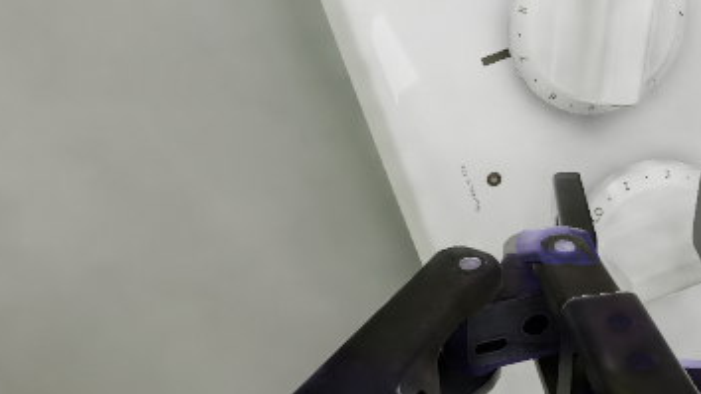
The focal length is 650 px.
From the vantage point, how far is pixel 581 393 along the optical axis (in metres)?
0.089

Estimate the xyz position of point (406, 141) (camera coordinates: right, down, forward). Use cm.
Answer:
(1.9, -1.7, 19.9)

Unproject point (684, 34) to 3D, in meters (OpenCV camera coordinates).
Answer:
(0.101, -0.049, 0.179)

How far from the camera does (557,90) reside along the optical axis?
17.8 centimetres

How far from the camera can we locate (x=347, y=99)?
28.5cm

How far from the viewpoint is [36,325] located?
0.289m

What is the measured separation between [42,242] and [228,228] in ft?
0.221

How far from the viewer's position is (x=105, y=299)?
29.2 cm

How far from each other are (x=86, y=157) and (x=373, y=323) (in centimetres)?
19.8

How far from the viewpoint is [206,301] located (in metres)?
0.301

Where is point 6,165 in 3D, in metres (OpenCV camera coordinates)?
(-0.121, -0.012, 0.268)

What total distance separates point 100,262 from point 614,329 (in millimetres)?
239

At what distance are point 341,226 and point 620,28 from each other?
0.579ft

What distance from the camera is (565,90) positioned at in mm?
176

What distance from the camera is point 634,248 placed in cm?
18.9

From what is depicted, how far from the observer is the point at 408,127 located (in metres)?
0.197
